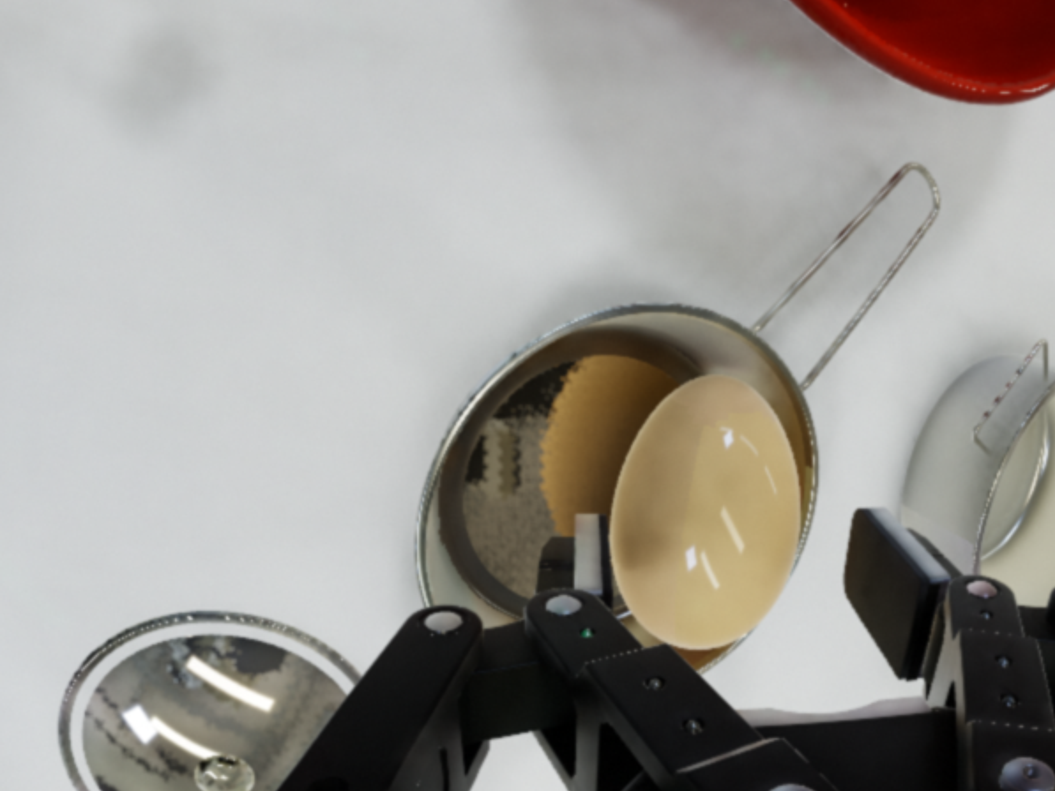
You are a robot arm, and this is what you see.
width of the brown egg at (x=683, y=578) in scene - 4.2 centimetres
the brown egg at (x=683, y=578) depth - 16.0 centimetres
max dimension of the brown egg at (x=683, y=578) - 6.2 centimetres
